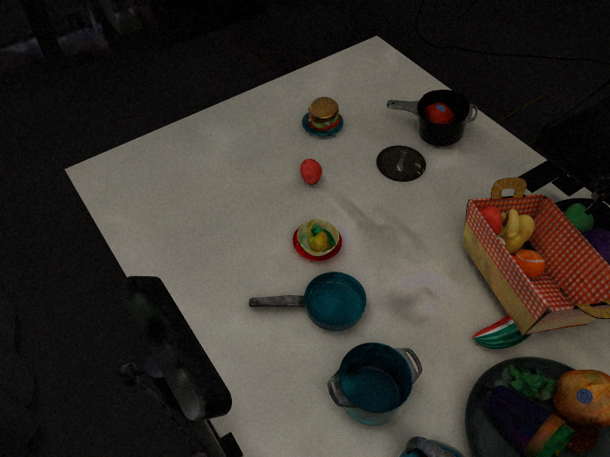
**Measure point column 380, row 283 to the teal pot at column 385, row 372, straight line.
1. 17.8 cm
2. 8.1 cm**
1.

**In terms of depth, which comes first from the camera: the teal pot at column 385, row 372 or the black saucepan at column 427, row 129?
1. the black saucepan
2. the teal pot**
2.

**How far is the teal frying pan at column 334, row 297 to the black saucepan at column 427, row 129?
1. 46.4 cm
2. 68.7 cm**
1.

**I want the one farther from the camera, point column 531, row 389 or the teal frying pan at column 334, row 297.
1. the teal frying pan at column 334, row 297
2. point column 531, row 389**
1.

